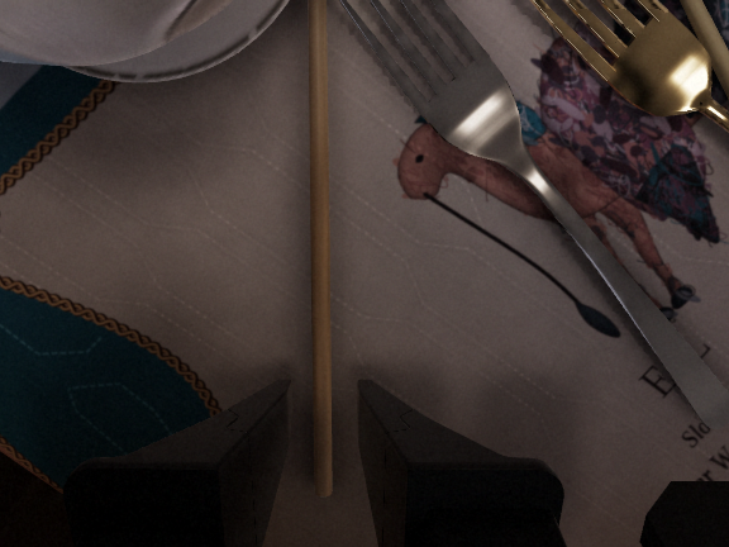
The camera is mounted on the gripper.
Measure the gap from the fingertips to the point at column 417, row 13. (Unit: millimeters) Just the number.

114

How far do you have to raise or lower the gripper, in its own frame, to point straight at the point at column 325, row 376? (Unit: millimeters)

10 down

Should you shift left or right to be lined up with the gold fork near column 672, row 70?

right

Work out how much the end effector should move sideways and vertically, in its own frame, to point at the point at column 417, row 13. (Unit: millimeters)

27 right and 104 up

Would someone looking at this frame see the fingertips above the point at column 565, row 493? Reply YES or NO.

YES

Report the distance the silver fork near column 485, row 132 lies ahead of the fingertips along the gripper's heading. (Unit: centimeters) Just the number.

3.6

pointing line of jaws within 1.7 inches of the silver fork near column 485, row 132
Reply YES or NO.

NO

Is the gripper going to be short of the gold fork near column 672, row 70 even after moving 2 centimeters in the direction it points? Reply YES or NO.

YES

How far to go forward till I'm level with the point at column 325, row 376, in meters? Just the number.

0.023

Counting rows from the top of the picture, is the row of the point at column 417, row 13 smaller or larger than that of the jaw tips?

smaller

